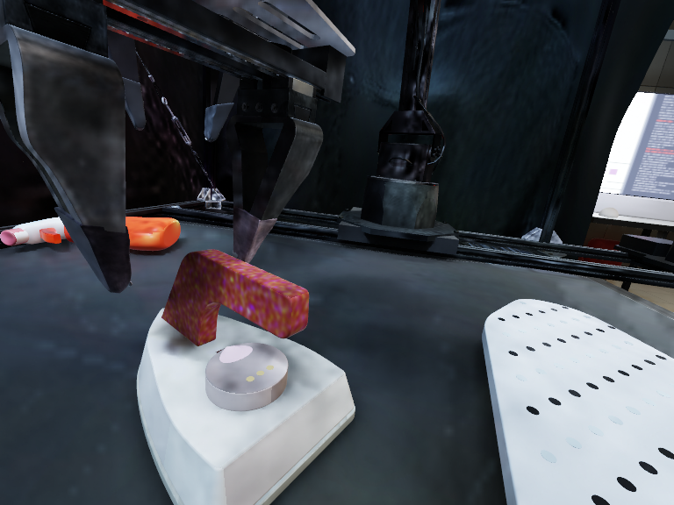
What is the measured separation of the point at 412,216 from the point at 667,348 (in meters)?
0.305

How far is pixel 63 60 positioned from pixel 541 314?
0.283 metres

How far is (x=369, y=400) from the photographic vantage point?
161 mm

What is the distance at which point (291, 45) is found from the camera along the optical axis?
0.506 ft

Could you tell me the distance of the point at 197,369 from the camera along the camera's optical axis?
134 millimetres

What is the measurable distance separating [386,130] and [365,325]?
15.00 inches

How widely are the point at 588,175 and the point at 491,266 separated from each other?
40.7 cm

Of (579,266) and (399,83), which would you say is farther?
(399,83)

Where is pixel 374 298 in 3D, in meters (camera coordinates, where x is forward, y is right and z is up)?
(0.295, 0.037, -0.045)

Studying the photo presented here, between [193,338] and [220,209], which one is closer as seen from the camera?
[193,338]

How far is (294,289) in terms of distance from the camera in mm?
107

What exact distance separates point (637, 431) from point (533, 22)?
2.302ft

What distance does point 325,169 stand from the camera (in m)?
0.703

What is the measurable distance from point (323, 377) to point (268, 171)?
102 millimetres

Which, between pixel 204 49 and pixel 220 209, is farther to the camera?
pixel 220 209

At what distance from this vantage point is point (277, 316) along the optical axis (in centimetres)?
10.6

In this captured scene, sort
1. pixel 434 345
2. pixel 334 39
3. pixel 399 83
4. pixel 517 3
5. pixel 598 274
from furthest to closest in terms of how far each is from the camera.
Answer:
1. pixel 399 83
2. pixel 517 3
3. pixel 598 274
4. pixel 434 345
5. pixel 334 39

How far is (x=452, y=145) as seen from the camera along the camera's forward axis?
651 mm

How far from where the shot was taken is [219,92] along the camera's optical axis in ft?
0.704

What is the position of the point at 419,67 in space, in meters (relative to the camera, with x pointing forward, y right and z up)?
(0.444, 0.123, 0.275)

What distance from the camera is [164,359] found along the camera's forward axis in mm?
138

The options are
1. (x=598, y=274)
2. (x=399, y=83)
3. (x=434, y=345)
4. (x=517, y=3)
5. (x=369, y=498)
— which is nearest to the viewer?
(x=369, y=498)

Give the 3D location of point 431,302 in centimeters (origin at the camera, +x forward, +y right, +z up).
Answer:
(29.9, 9.4, -5.1)
